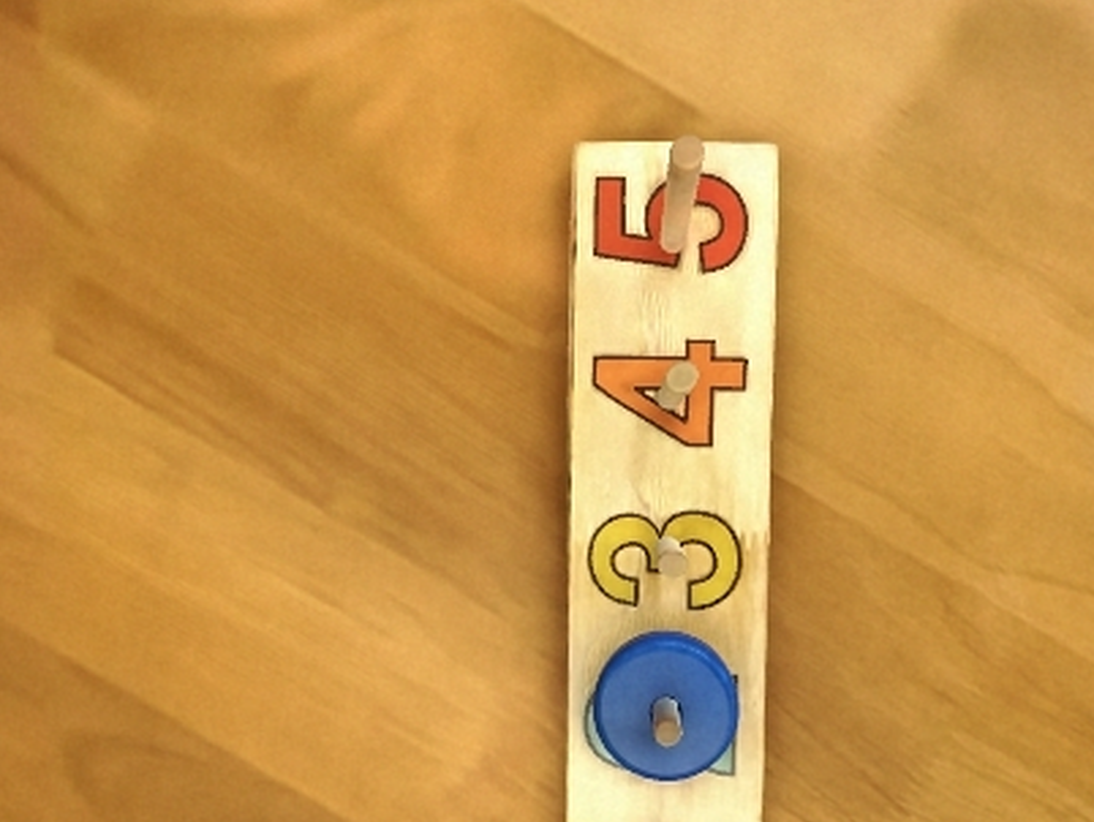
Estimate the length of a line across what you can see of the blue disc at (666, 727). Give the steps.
Actual span ≈ 3.9 cm
Endpoints: (666, 631), (666, 781)
Apparent span = 781 - 631 = 150 px
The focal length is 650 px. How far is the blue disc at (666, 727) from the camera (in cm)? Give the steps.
Distance from the camera = focal length * actual span / apparent span = 650 * 3.9 / 150 = 16.9 cm
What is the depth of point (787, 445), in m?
0.19
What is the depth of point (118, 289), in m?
0.19
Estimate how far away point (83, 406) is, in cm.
18.9
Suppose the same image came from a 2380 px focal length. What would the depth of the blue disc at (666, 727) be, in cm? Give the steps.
Distance from the camera = focal length * actual span / apparent span = 2380 * 3.9 / 150 = 61.9 cm
